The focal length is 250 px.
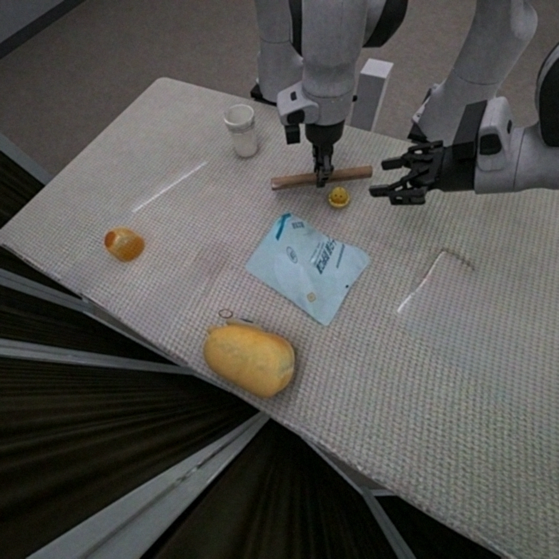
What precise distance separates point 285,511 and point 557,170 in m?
0.59

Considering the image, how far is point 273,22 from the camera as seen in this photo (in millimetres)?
614

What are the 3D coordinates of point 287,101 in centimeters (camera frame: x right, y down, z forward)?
(1.4, -30.5, 43.3)

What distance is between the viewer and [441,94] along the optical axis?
603 mm

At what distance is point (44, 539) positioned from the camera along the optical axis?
0.15m

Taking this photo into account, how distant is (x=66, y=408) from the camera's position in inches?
12.77

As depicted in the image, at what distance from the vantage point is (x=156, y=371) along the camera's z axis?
0.85 metres

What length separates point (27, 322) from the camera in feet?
2.04

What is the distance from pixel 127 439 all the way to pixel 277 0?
897mm

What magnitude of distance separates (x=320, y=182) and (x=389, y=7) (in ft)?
0.93

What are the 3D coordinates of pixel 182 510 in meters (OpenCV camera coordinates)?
(-0.084, 0.199, 0.217)

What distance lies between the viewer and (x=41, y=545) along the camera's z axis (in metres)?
0.15

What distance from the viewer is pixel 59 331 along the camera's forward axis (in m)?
0.70

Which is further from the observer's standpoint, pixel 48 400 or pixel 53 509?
pixel 48 400

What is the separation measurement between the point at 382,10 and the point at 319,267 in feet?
1.36

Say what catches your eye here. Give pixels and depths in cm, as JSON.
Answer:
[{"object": "light blue packaging bag", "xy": [308, 267], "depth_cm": 54.4}, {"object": "brown wooden rolling pin", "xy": [281, 181], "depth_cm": 59.8}, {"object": "orange translucent dome", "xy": [116, 241], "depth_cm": 56.3}, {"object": "yellow plush toy", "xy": [253, 358], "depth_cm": 39.4}]

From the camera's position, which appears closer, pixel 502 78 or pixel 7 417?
pixel 7 417

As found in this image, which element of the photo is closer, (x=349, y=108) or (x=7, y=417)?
(x=7, y=417)
